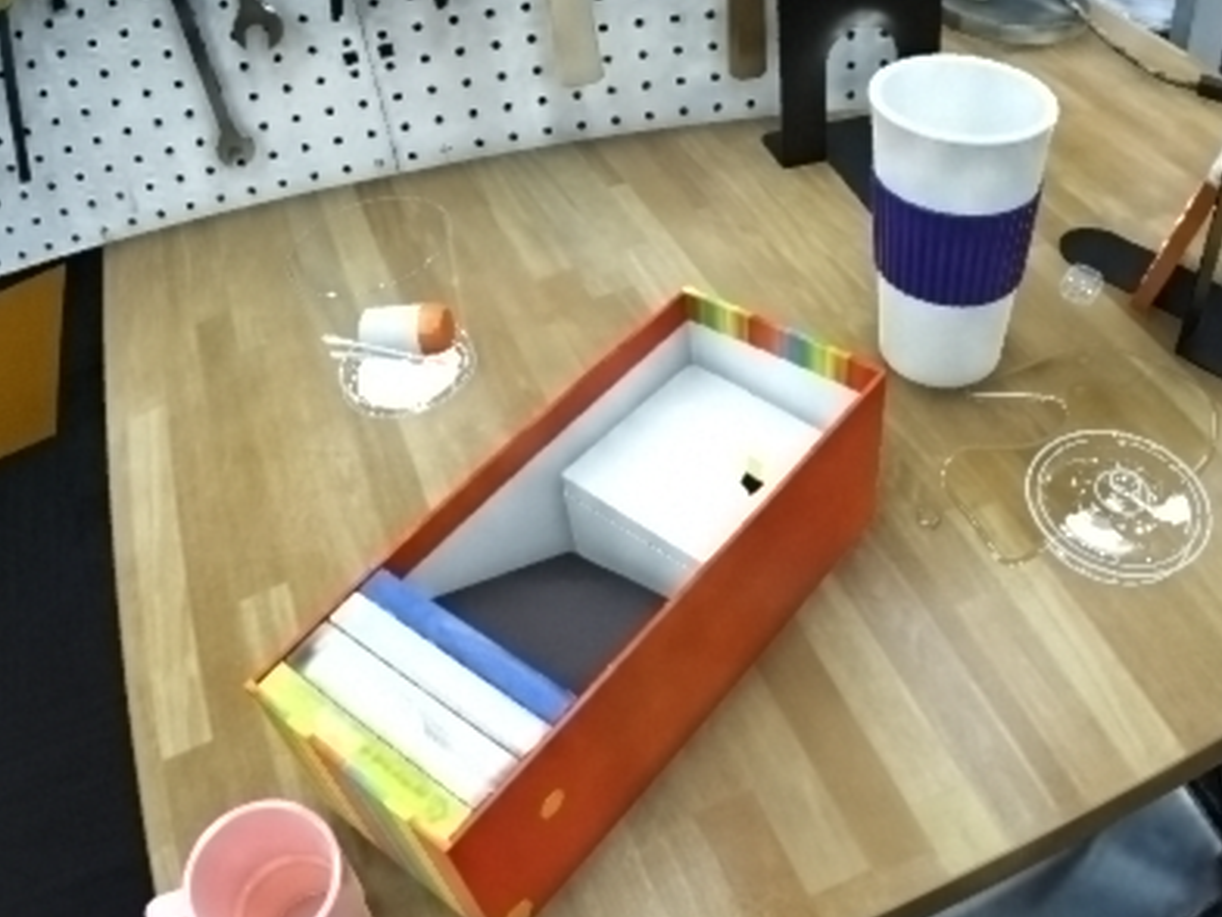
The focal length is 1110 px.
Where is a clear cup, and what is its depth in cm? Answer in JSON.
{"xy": [384, 338], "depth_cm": 55.1}
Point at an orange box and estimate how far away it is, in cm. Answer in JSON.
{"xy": [653, 722], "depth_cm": 42.3}
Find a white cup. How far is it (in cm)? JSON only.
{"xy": [952, 110], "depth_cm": 51.4}
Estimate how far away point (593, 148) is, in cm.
76.5
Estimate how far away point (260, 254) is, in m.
0.730
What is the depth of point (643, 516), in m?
0.469
